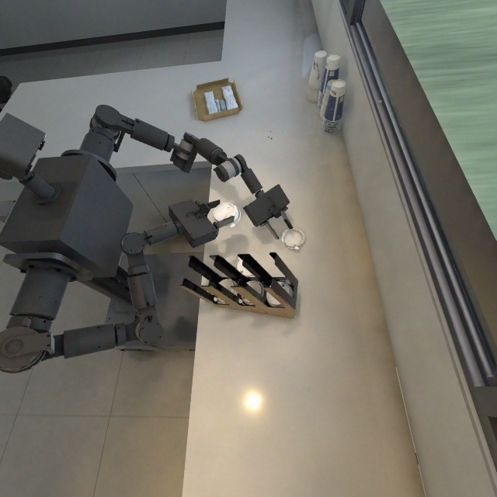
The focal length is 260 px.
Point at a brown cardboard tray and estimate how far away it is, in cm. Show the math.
Location: (205, 115)
Edge pixels: (194, 105), (238, 94)
Span in the image = √((238 − 194)² + (105 − 94)²) = 45 px
Actual span ≈ 26.6 cm
Distance from the camera = focal length × actual span / span in the image = 260 × 26.6 / 45 = 153.7 cm
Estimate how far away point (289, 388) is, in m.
0.834
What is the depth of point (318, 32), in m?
1.783
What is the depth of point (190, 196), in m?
1.628
